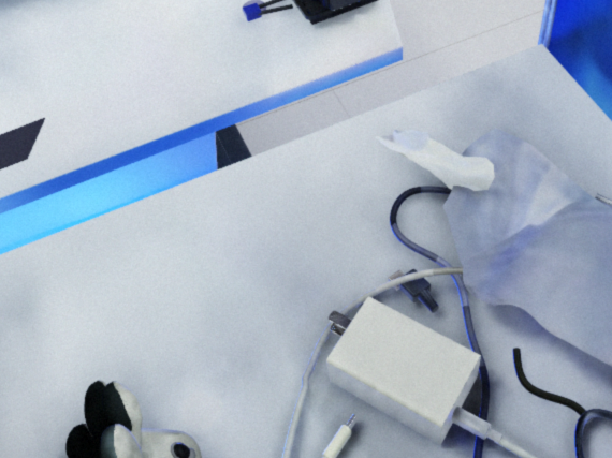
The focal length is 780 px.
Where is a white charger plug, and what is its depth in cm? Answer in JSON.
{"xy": [368, 365], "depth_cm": 39.7}
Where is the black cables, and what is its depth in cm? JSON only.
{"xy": [483, 378], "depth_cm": 41.6}
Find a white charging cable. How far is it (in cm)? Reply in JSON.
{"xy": [481, 430], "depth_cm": 38.4}
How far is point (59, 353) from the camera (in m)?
0.440
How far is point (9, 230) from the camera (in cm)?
75.8
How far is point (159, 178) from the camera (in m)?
0.796
